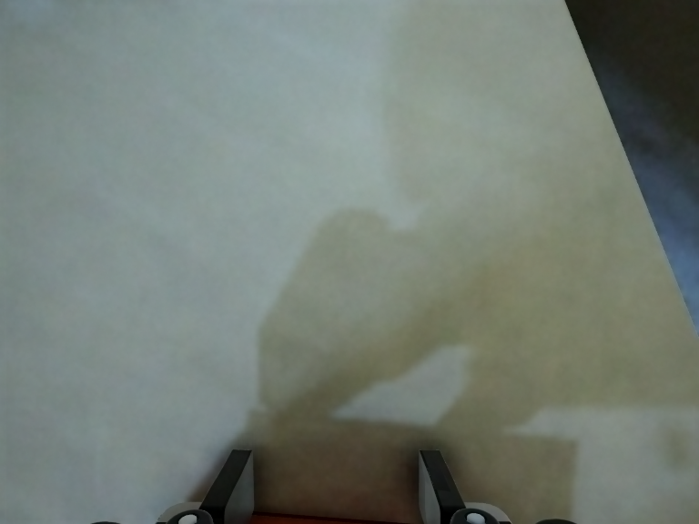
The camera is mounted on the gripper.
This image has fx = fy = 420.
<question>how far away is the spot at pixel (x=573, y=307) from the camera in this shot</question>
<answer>That's 15.6 centimeters.</answer>
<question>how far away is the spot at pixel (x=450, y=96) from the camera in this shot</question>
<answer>That's 15.5 centimeters.</answer>
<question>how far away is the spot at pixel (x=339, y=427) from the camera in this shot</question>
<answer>That's 15.6 centimeters.</answer>
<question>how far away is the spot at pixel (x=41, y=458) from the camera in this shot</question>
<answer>That's 15.6 centimeters.</answer>
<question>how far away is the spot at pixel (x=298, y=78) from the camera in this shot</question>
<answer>That's 15.5 centimeters.</answer>
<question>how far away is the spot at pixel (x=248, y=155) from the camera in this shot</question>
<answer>That's 15.5 centimeters.</answer>
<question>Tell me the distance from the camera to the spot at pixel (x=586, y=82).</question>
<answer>That's 15.5 centimeters.</answer>
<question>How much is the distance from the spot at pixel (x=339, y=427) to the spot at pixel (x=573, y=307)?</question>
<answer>Somewhere around 9.8 centimeters.</answer>
